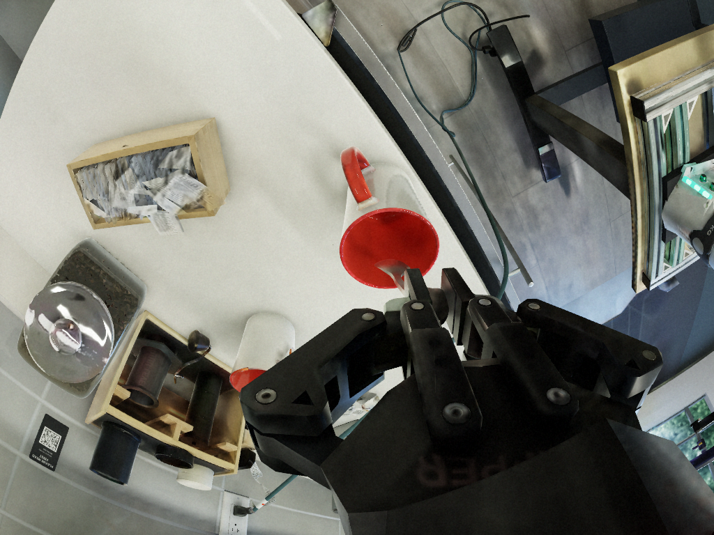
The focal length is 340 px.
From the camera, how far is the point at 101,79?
0.890ft

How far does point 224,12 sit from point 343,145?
191mm

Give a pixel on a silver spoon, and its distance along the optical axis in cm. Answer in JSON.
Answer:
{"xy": [392, 269], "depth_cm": 27.0}

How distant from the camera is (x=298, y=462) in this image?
75 mm

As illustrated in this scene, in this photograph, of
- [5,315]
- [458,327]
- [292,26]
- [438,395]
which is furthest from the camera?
[5,315]

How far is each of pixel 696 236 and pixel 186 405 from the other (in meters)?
1.025

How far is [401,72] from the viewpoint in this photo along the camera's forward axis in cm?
103.5

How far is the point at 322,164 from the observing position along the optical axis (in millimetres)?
364

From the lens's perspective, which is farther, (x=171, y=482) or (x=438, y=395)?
(x=171, y=482)

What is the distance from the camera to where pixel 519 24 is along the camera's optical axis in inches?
35.21

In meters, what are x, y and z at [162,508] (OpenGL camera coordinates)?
(-0.354, -0.437, -0.444)

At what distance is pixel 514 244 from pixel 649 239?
949 mm

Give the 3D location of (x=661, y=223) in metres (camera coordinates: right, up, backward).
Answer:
(0.639, 0.093, -0.516)

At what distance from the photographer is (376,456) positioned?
67mm

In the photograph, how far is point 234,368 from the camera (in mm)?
441

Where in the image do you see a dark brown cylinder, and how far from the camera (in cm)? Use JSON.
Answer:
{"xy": [148, 365], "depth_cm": 48.8}

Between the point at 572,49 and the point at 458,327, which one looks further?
the point at 572,49

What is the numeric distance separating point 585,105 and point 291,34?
1341mm

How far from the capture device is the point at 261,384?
3.32 inches
